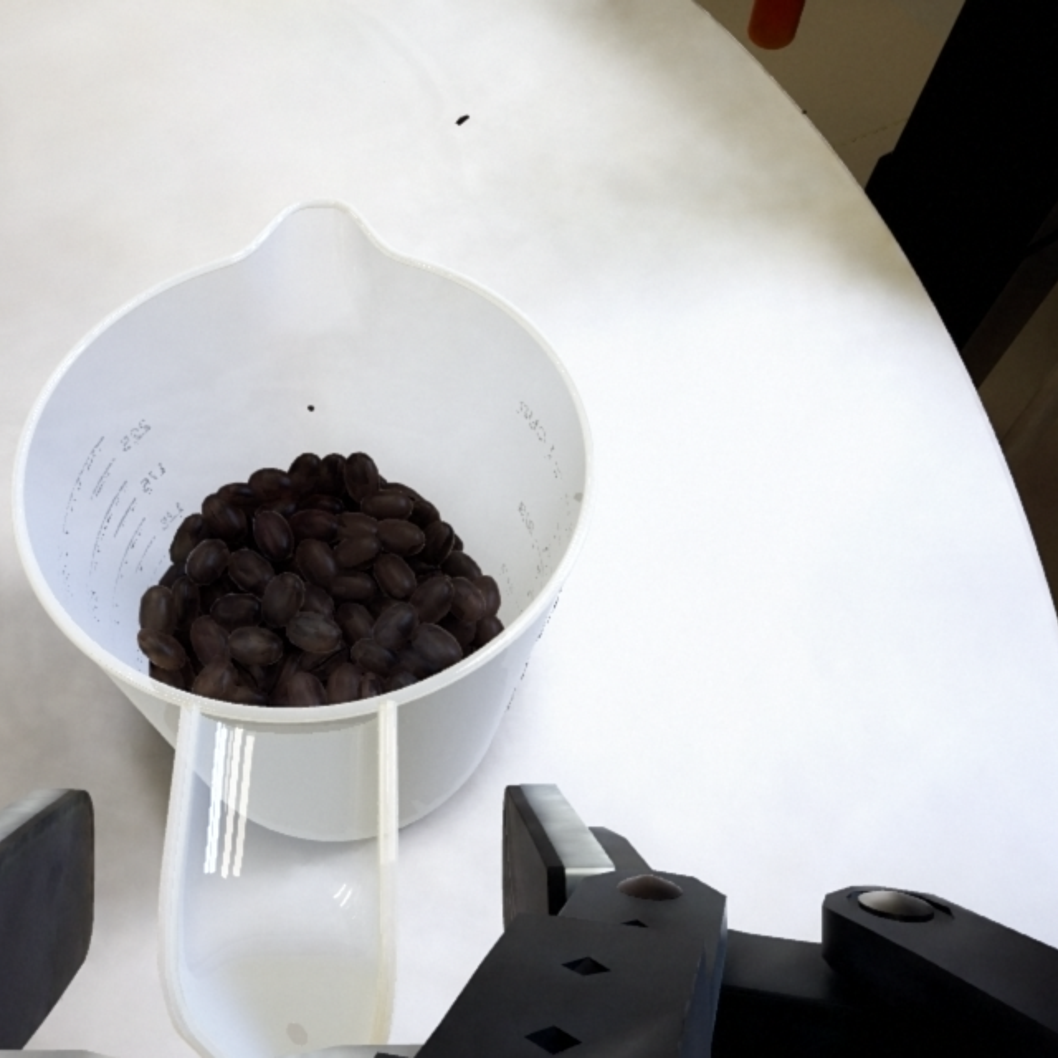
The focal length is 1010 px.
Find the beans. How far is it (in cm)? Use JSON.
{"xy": [374, 567], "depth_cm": 19.7}
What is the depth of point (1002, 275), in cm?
40.8
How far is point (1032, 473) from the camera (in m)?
1.122
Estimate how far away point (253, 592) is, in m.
0.191
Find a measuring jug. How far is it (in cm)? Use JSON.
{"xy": [288, 382], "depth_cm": 18.9}
